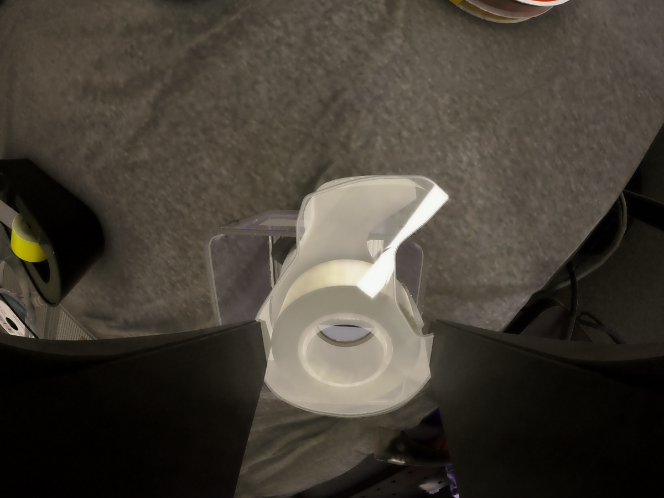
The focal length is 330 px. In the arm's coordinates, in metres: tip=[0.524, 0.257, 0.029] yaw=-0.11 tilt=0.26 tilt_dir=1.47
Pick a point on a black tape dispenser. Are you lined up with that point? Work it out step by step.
Black tape dispenser: at (77, 233)
Where the gripper would land: (350, 220)
Gap right in the image ≈ -0.201 m
Gap up in the image ≈ -0.001 m
Image right, in the arm's axes = (cos(yaw), sin(yaw)) = (cos(-0.11), sin(-0.11)) = (0.994, -0.110)
Image up, in the arm's axes = (-sin(yaw), cos(yaw)) = (0.110, 0.994)
Move = gap right × image right + gap up × image up = -0.201 × (0.994, -0.110) + (-0.001) × (0.110, 0.994) = (-0.200, 0.021) m
Target = tip + move = (0.524, 0.257) + (-0.200, 0.021) = (0.324, 0.278) m
Distance to move = √((-0.200)² + 0.021²) = 0.201 m
Lined up (within 0.02 m)? 0.201 ≥ 0.02, so no
